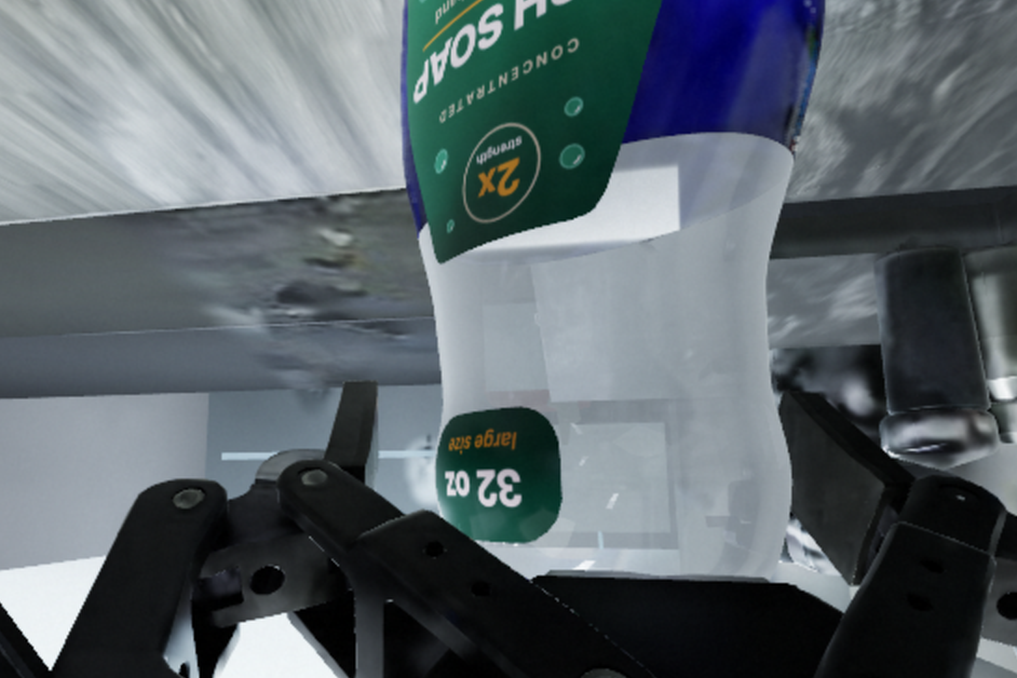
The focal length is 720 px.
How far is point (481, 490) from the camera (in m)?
0.138
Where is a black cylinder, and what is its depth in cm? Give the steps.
Position in the image: (915, 295)
Endpoints: (900, 249), (946, 469)
Size in pixels = sqrt((946 - 900)**2 + (469 - 249)**2) = 225 px
True size ~ 19.5 cm
Distance from the camera = focal length * true size / size in pixels = 720 * 19.5 / 225 = 62.4 cm
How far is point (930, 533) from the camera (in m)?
0.094
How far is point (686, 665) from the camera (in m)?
0.082
